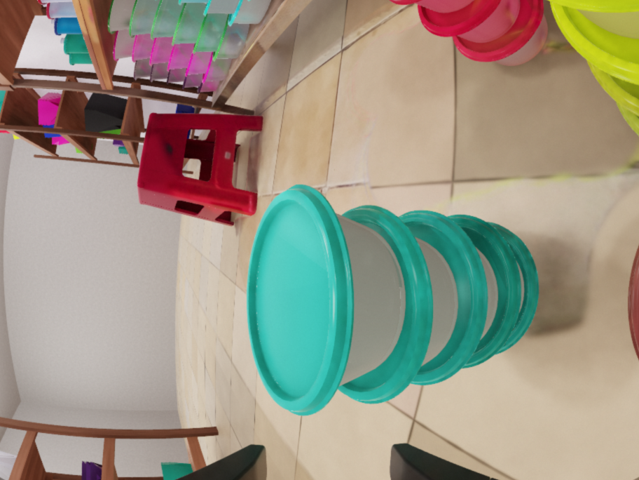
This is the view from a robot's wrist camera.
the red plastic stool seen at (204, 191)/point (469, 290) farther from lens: red plastic stool seen at (204, 191)
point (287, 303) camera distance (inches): 7.9
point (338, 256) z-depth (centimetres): 14.8
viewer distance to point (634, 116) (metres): 0.167
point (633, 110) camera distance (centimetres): 13.9
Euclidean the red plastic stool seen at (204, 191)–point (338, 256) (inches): 42.2
